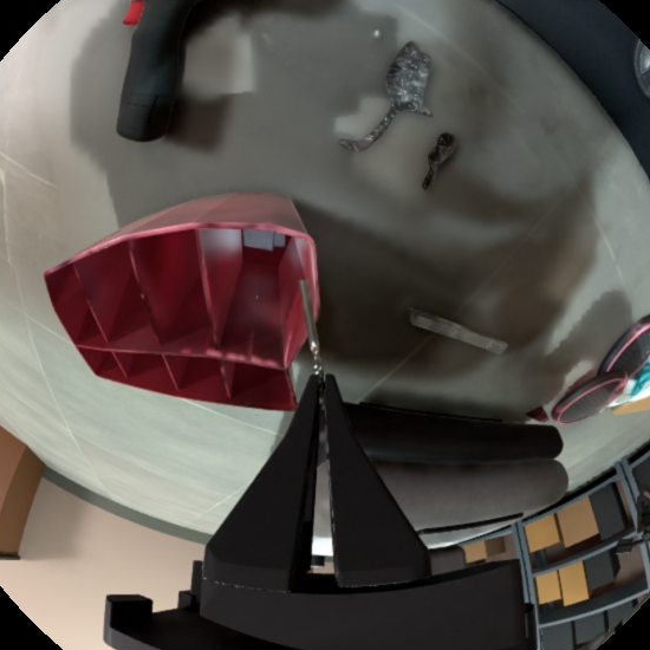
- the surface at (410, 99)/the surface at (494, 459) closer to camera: The surface at (410, 99)
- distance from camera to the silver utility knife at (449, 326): 0.32m
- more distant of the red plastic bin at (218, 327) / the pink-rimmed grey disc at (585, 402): The pink-rimmed grey disc
